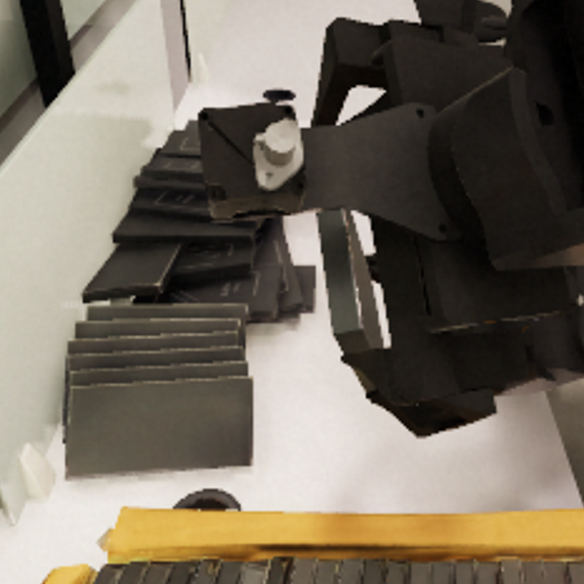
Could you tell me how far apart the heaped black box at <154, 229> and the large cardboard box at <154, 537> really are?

565 millimetres.

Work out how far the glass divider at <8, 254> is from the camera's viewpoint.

680 millimetres.

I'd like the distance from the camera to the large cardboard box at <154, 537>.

479 millimetres.

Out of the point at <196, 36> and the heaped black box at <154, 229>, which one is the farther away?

The point at <196, 36>.

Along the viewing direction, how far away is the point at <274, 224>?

1022 millimetres.

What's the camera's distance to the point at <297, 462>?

766 millimetres.

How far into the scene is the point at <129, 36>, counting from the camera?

1018 millimetres.

